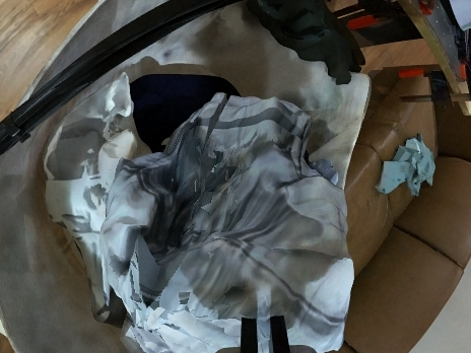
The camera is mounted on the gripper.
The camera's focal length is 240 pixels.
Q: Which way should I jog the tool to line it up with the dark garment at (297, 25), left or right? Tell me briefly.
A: The dark garment at (297, 25) lies to the gripper's right.
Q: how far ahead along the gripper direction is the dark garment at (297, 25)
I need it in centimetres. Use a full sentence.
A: In the gripper's forward direction, the gap from the tips to the dark garment at (297, 25) measures 17.6 centimetres.
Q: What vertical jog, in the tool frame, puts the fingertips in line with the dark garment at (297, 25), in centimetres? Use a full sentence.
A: In the gripper frame, the vertical correction needed to align with the dark garment at (297, 25) is 23.2 centimetres up.
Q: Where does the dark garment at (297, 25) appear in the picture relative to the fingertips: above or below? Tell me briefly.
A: In the picture, the dark garment at (297, 25) is above the fingertips.
